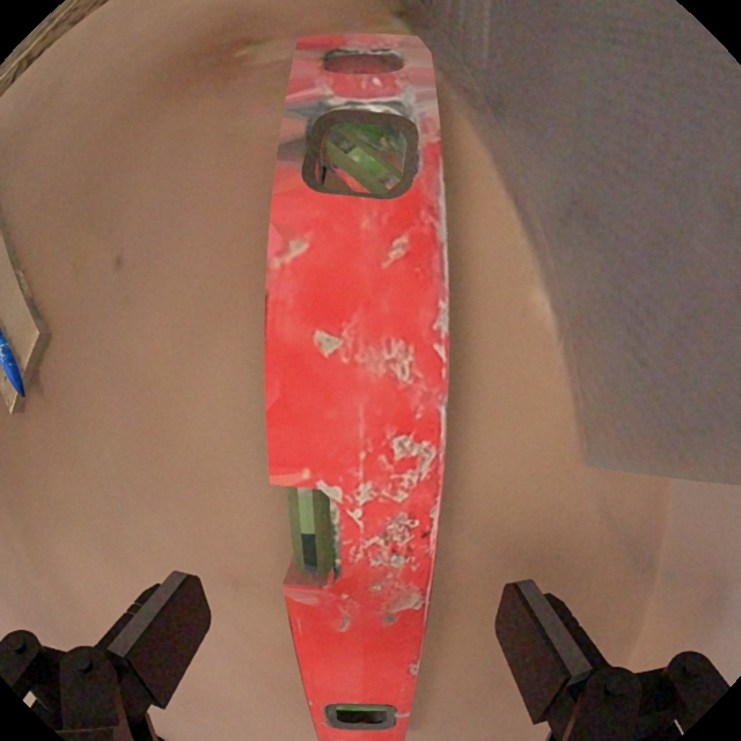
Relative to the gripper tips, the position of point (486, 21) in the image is higher.
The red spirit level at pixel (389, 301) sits 92 mm from the gripper's fingertips.
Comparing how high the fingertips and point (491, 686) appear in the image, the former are higher.
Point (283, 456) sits 52 mm from the gripper's fingertips.
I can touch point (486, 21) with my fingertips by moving 60 mm to the right, 227 mm up and 21 mm forward.
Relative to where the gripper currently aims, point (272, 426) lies 26 mm to the left and 46 mm up.
